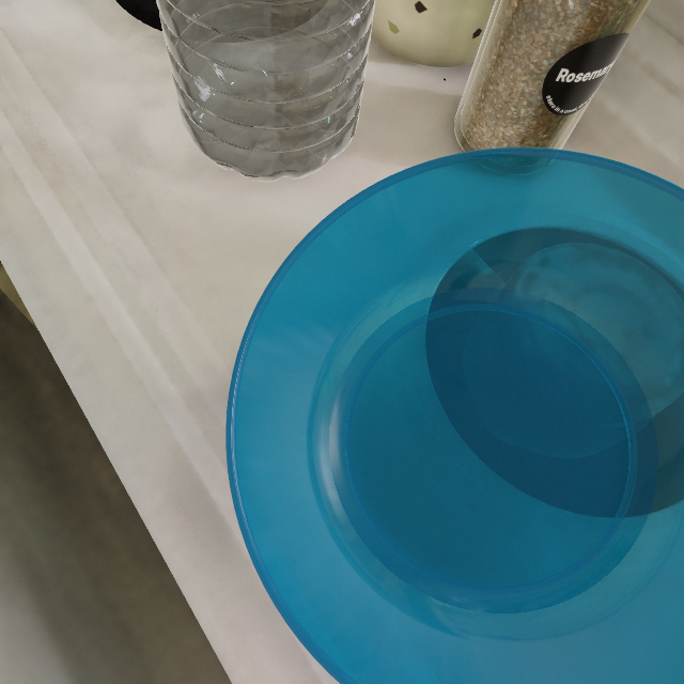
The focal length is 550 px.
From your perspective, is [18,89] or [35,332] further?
[35,332]

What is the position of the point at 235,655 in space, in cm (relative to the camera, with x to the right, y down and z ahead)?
(-2.2, 6.6, 11.7)

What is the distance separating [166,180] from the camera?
0.198 metres

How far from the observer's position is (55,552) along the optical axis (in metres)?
0.207

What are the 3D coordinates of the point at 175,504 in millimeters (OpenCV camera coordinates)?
(-38, 38, 128)

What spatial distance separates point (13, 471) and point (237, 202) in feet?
0.456

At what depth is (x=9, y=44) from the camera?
0.216 meters

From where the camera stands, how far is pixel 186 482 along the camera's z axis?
130 mm

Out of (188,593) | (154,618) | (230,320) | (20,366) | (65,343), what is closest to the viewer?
(188,593)

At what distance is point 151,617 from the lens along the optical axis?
28.5 cm

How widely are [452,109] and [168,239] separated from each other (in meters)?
0.127

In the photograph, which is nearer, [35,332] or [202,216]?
[202,216]

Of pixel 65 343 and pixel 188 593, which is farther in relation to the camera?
pixel 65 343

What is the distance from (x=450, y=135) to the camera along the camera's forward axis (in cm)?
22.0

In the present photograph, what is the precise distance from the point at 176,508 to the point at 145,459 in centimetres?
1.4

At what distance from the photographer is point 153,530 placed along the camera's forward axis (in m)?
0.128

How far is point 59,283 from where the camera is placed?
0.150 m

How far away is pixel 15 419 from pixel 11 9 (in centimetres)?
18.2

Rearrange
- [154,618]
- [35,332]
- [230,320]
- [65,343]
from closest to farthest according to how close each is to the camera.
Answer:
[65,343]
[230,320]
[154,618]
[35,332]

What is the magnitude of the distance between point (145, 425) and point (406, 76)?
18.0 cm

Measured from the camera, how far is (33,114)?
0.627 feet

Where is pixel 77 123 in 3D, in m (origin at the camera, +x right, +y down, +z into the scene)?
(-0.098, -0.081, 0.205)

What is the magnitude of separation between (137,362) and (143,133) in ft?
0.348
